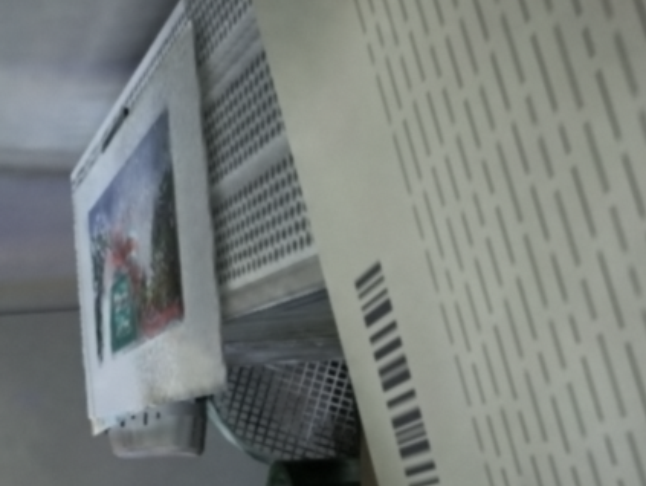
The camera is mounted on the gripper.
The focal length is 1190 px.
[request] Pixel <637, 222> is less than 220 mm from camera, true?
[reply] yes
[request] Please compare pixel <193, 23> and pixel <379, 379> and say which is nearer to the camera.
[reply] pixel <379, 379>
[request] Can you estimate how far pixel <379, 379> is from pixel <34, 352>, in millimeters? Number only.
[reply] 1623
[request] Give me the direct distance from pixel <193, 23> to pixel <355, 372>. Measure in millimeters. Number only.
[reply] 205
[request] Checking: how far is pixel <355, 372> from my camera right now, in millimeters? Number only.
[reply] 206
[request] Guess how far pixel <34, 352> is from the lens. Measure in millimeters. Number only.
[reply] 1750
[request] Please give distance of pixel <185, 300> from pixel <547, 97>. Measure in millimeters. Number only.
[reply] 288
